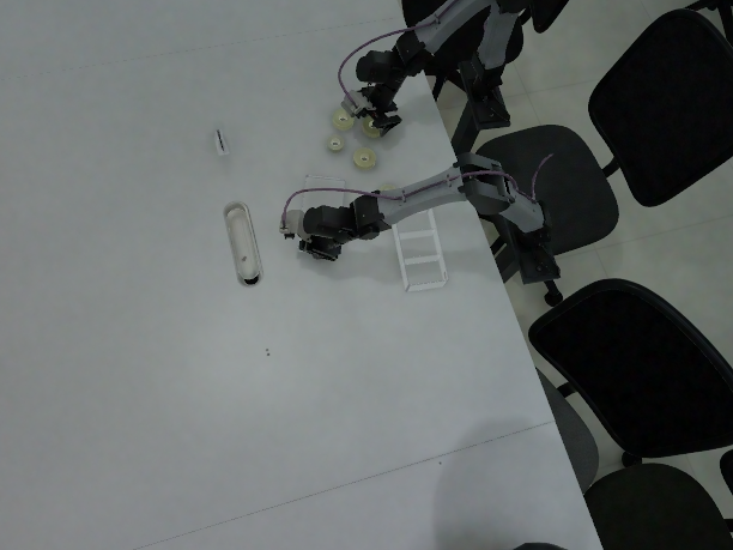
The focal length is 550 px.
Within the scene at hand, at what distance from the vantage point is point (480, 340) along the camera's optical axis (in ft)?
4.370

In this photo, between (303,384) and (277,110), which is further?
(277,110)

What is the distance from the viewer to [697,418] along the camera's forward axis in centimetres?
124.8

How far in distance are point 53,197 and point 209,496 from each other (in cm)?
81.8

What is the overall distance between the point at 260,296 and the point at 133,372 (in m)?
0.328

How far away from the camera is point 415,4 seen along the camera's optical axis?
6.782 feet

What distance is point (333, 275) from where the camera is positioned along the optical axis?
4.442ft

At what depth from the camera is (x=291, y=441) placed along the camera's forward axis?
1.218 metres

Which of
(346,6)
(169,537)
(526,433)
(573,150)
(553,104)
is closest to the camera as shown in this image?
(169,537)

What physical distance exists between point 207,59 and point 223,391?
0.920 m

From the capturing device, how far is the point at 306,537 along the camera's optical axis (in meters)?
1.158

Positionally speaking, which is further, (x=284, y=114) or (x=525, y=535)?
(x=284, y=114)

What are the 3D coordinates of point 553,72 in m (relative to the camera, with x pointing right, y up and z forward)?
(0.886, 0.957, 2.585)

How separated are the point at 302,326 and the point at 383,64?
64.0 centimetres

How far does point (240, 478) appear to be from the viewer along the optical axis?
3.883 feet

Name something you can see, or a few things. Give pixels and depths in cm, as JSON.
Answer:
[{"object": "clear box", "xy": [416, 258], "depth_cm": 132.9}, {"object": "cable slot cover", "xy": [240, 223], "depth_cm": 139.4}, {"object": "office chair", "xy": [636, 393], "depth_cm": 138.8}]

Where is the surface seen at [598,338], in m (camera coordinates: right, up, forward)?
(0.585, -0.160, 1.384)

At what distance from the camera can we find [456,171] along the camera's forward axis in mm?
1049
